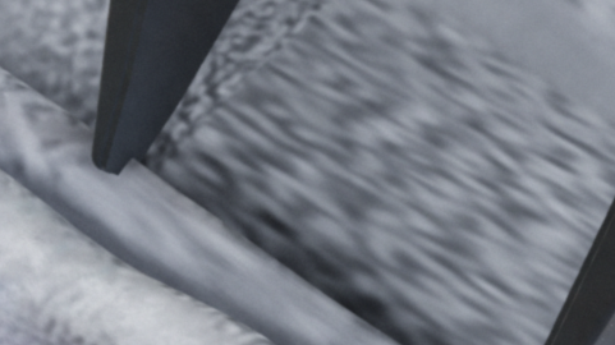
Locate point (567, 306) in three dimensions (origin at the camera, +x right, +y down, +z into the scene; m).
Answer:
(0.036, 0.019, 0.540)

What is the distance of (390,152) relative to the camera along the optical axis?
0.611 metres

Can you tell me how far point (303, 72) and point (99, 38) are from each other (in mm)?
33

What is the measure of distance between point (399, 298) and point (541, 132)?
3.7 cm

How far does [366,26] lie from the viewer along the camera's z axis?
62.3cm

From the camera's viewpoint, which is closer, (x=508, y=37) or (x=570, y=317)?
(x=570, y=317)

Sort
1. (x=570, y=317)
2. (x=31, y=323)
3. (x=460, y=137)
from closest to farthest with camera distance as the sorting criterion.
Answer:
1. (x=570, y=317)
2. (x=31, y=323)
3. (x=460, y=137)

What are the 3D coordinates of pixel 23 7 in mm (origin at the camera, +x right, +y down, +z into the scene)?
(-46, -27, 624)

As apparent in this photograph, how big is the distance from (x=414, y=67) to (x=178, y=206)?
5.4 centimetres

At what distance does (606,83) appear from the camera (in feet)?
2.032

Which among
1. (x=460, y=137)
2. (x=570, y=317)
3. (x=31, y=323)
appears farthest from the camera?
(x=460, y=137)

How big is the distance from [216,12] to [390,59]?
4.3 cm

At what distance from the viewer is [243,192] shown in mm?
608

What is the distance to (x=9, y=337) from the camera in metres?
0.577

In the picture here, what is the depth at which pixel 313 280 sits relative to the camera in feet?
1.969

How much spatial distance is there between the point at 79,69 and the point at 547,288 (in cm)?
8.3

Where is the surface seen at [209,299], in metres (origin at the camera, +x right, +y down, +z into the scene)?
(-0.015, 0.019, 0.584)

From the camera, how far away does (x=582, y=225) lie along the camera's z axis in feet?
1.985

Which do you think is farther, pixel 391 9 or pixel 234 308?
pixel 391 9

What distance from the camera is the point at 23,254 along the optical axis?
573 millimetres

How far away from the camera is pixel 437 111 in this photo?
615mm

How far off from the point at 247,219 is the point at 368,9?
0.043m

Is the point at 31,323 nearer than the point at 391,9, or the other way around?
the point at 31,323
